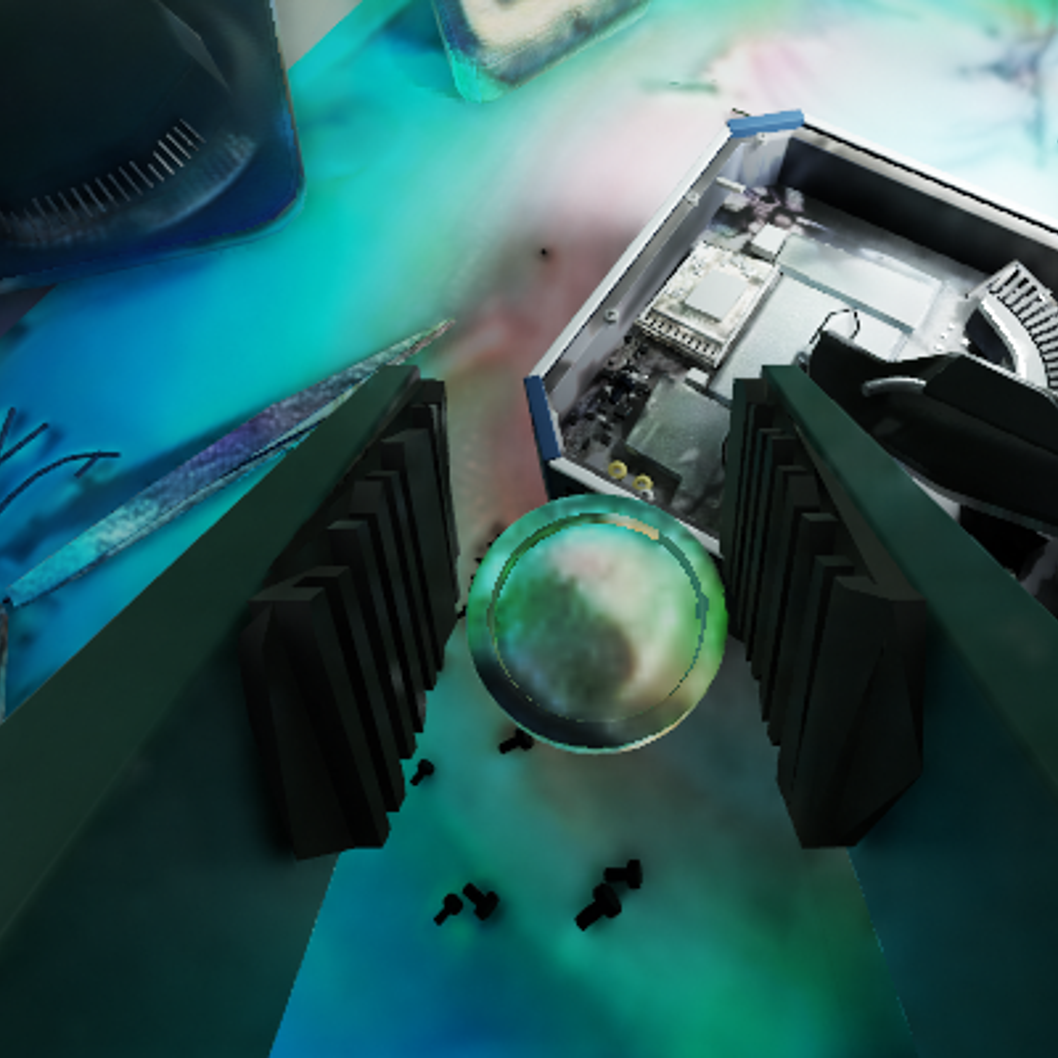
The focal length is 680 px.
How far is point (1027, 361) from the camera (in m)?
0.167
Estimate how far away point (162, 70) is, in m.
0.215
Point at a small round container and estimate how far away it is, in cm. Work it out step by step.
Pixel: (646, 633)
Endpoints: (465, 624), (727, 624)
Size in the image = 727 - 465 = 262 px
Real size: about 3.1 cm
Depth = focal length * real size / size in the image = 680 * 3.1 / 262 = 8.0 cm
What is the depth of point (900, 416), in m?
0.130
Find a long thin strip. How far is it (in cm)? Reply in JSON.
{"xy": [175, 503], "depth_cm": 17.8}
